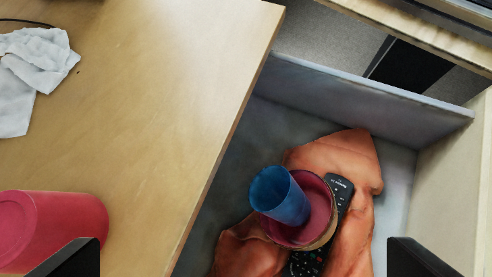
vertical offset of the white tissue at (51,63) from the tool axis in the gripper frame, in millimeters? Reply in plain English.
Aligning the fingers with the white tissue at (51,63), as seen in the wrist camera, takes a vertical move of 113 millimetres up.
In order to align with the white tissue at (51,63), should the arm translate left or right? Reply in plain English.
From the hand's current position, the white tissue at (51,63) is to the left.
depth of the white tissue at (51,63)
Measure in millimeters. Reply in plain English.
The range from the camera to the white tissue at (51,63) is 351 millimetres.
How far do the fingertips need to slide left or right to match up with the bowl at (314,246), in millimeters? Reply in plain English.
Lining my fingers up with the bowl at (314,246) takes a sideways move of 97 millimetres to the right.
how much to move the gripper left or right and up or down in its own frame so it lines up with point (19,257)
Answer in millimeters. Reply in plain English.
In the gripper frame, pointing the fingers straight at point (19,257) calls for a shift of 159 millimetres to the left and 54 millimetres down.
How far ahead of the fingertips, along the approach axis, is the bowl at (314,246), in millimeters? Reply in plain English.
Projected onto the approach axis, the distance from the fingertips to the bowl at (314,246) comes to 287 millimetres.
